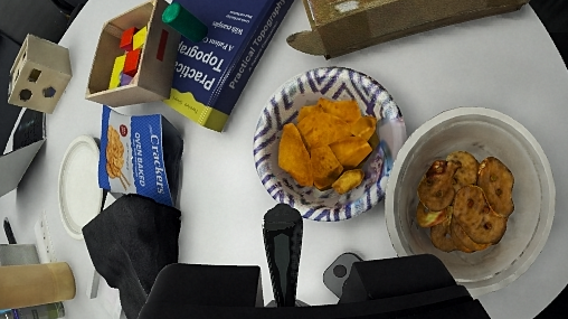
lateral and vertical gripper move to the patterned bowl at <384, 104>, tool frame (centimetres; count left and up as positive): (-10, 9)
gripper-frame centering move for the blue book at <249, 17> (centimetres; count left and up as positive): (3, 18)
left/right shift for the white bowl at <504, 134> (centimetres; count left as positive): -19
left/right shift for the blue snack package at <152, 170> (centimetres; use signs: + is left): 17
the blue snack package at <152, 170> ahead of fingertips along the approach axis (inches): 9
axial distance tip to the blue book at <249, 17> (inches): 10
